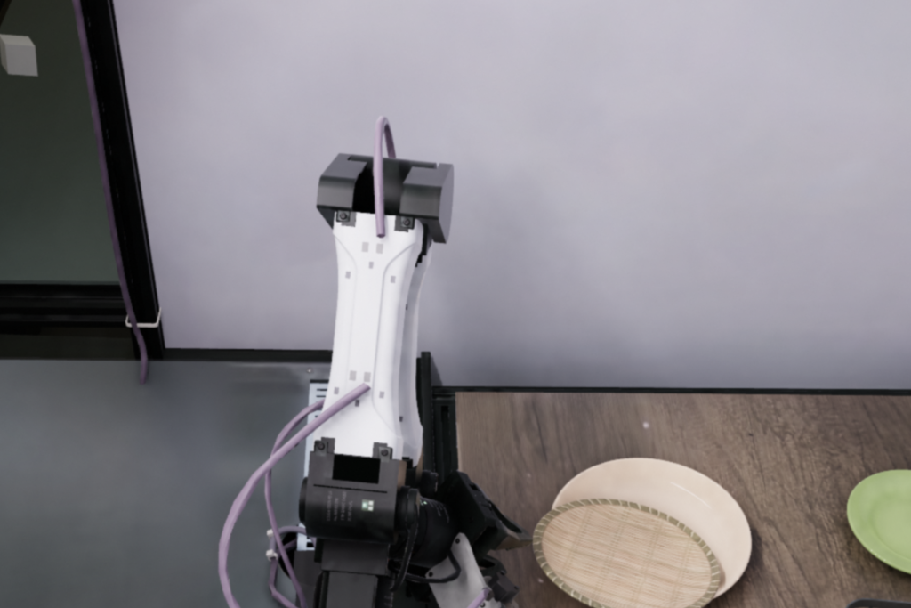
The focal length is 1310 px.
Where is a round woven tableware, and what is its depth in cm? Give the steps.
Position in the image: (630, 540)
Edges: (533, 533), (718, 585)
Size in pixels = √((718 − 533)² + (585 − 533)²) = 192 px
True size ≈ 18.2 cm
Distance from the camera = focal length × true size ÷ size in pixels = 1310 × 18.2 ÷ 192 = 124.2 cm
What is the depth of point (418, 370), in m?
1.482
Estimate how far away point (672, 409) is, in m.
1.454
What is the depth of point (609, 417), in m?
1.437
